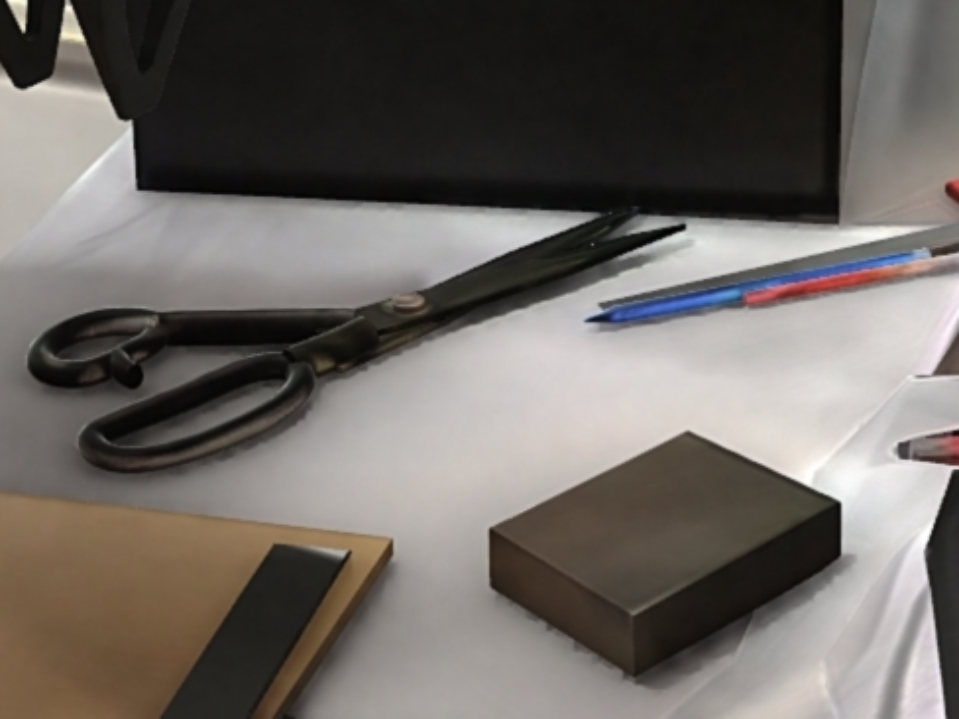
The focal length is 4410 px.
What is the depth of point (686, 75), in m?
1.59
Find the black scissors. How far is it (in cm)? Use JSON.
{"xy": [299, 329], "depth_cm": 151.3}
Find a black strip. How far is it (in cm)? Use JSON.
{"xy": [240, 674], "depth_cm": 128.7}
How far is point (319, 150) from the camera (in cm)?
162.2
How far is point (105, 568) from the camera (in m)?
1.36
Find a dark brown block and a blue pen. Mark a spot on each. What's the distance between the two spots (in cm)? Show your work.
Dark brown block: at (635, 598), depth ~ 130.5 cm
Blue pen: at (735, 289), depth ~ 154.0 cm
Difference in the image plane ~ 8.4 cm
Depth difference = 154.0 - 130.5 = 23.5 cm
Distance = sqrt(difference in the image plane**2 + depth difference**2) = sqrt(8.4**2 + 23.5**2) = 25.0 cm
